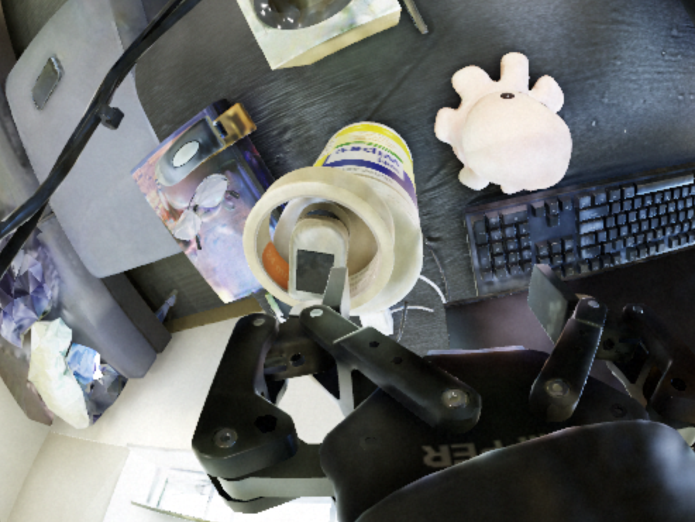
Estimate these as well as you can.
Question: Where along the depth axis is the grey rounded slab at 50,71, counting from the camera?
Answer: The grey rounded slab at 50,71 sits about 63.0 cm away.

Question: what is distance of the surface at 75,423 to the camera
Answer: About 112.4 cm from the camera.

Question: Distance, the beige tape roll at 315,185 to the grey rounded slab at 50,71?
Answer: Just about 103.8 cm.

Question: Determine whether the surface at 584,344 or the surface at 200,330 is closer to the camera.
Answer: I'd say the surface at 584,344.

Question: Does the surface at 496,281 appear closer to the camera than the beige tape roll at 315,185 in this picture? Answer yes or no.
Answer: No.

